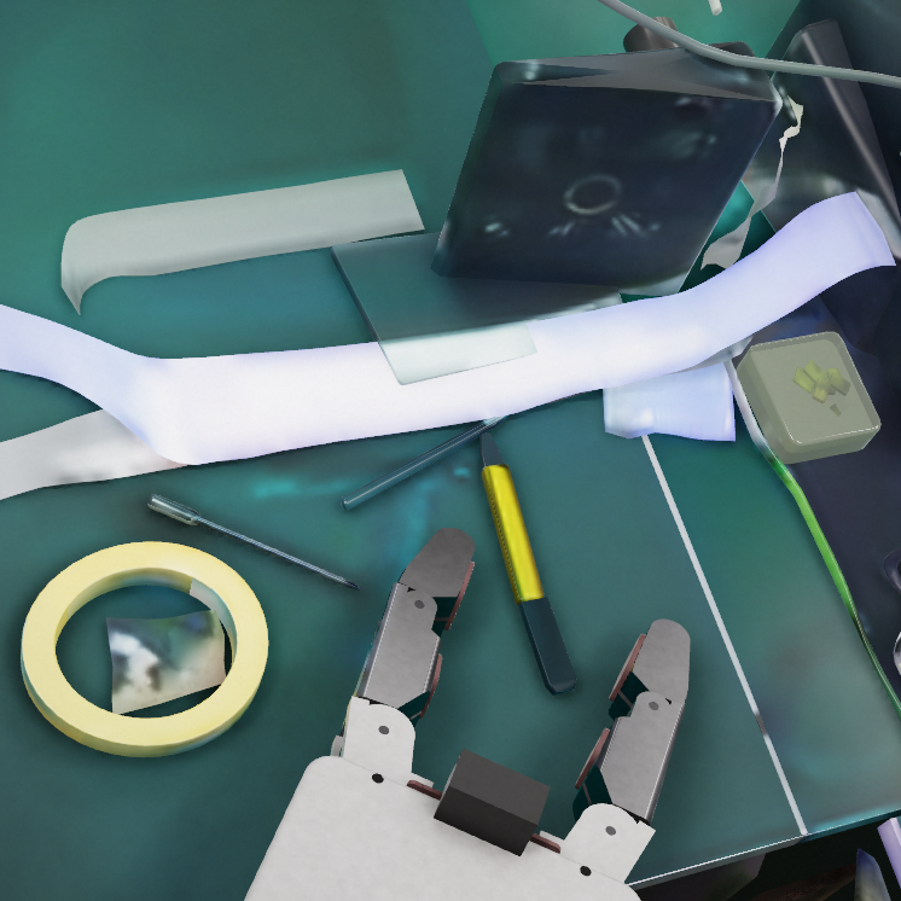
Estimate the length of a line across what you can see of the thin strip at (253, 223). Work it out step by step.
True span ≈ 20.2 cm
Opposite edges: (61, 271), (408, 185)
Apparent span = √((408 - 61)² + (271 - 185)²) = 357 px
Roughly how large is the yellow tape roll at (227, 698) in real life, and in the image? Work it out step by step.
True span ≈ 11.6 cm
Opposite edges: (20, 649), (267, 649)
Apparent span = 267 - 20 = 247 px
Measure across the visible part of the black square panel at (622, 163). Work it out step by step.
True span ≈ 25.4 cm
Opposite edges: (344, 281), (781, 96)
Apparent span = √((781 - 344)² + (281 - 96)²) = 475 px
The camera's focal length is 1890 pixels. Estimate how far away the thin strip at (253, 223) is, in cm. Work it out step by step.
Distance = focal length · true span / apparent span = 1890 · 20.2 / 357 = 106.9 cm
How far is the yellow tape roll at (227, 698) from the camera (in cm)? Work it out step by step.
Distance = focal length · true span / apparent span = 1890 · 11.6 / 247 = 88.8 cm
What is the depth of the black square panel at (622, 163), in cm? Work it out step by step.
Distance = focal length · true span / apparent span = 1890 · 25.4 / 475 = 101.1 cm
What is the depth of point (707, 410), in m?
1.030
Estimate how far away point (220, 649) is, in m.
0.916
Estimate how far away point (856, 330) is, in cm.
105.4
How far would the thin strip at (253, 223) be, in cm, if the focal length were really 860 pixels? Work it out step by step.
Distance = focal length · true span / apparent span = 860 · 20.2 / 357 = 48.7 cm
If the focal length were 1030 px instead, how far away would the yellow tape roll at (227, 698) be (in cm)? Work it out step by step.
Distance = focal length · true span / apparent span = 1030 · 11.6 / 247 = 48.4 cm
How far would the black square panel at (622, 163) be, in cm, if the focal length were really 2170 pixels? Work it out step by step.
Distance = focal length · true span / apparent span = 2170 · 25.4 / 475 = 116.0 cm
